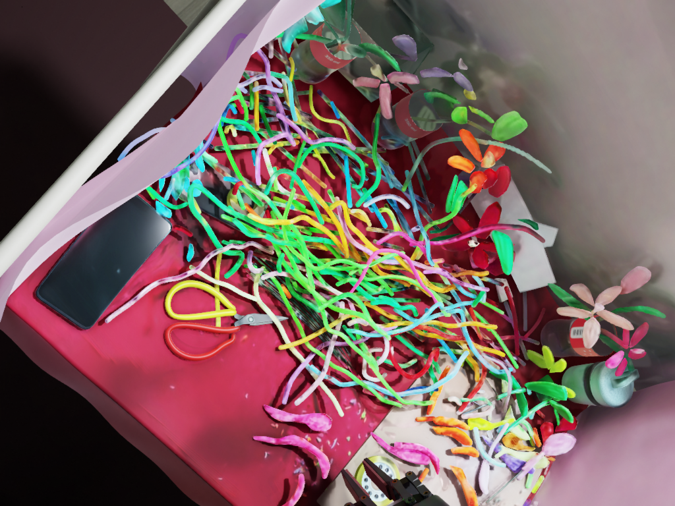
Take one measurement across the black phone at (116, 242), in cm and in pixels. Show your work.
Real size: about 16.4 cm
Endpoints: (58, 313), (148, 204)
Size in the image = sqrt((148 - 58)^2 + (313 - 204)^2) = 141 px
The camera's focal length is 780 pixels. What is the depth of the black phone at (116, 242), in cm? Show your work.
Depth = focal length * real size / size in the image = 780 * 16.4 / 141 = 90.7 cm
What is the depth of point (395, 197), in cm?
104.0
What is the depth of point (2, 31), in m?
1.599
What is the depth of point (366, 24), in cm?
109.1
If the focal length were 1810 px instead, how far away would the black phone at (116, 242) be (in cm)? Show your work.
Depth = focal length * real size / size in the image = 1810 * 16.4 / 141 = 210.5 cm
